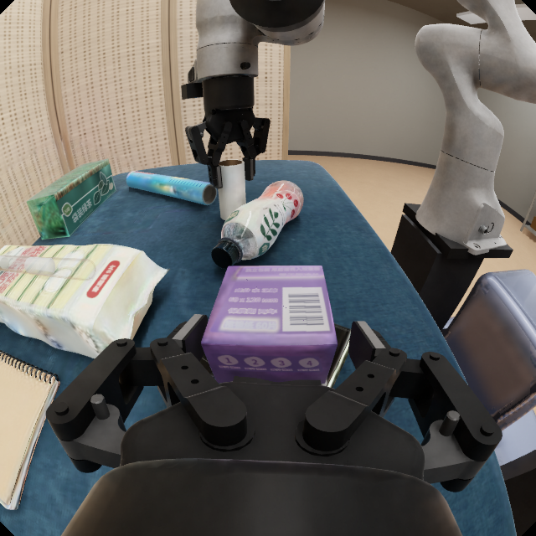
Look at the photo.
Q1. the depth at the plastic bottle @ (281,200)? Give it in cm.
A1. 36.0

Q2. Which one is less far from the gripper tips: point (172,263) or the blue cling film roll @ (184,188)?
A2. point (172,263)

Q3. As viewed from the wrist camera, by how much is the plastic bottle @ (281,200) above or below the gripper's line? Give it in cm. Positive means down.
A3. -9.5

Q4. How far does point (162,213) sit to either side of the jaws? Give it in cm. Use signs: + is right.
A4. -23.2

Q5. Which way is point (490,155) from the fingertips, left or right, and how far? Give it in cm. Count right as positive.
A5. 33.3

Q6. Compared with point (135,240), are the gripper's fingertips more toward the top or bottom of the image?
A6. bottom

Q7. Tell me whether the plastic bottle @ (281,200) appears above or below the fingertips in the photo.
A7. above

